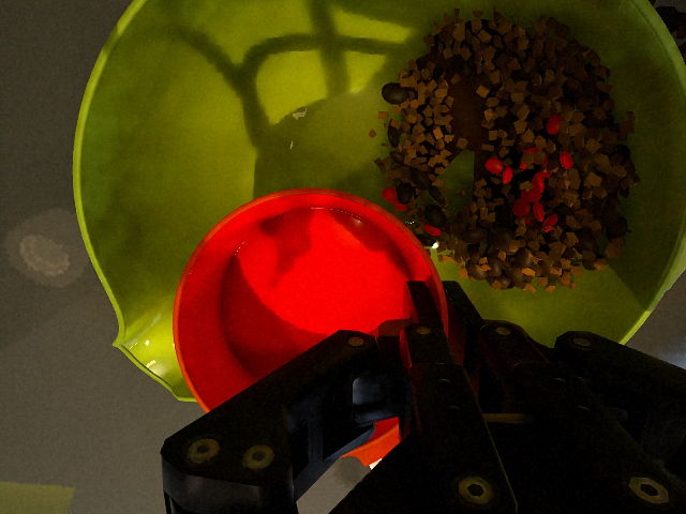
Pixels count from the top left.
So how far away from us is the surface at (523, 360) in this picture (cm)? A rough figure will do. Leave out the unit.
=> 11
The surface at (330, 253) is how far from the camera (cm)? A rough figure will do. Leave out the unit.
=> 19
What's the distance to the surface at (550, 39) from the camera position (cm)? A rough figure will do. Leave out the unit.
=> 15
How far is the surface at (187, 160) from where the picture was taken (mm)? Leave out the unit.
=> 195
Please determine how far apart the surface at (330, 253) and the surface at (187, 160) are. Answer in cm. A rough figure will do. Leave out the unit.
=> 7
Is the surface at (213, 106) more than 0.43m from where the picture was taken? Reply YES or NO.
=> NO
